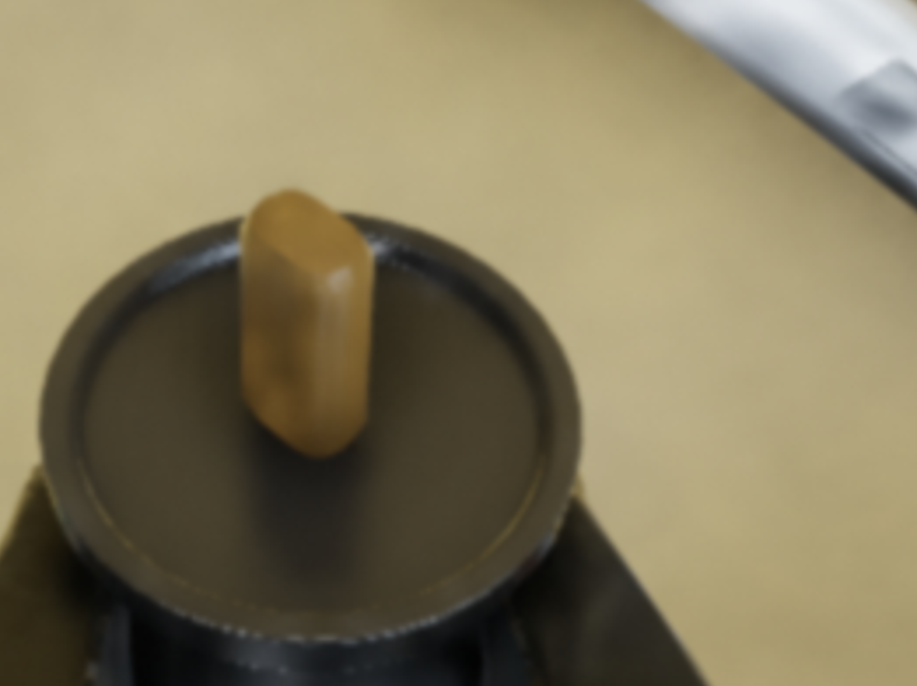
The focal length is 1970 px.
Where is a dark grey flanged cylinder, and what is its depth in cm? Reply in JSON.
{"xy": [246, 372], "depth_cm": 10.1}
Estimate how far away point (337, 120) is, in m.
0.154
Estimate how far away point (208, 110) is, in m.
0.154
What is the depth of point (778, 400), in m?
0.169
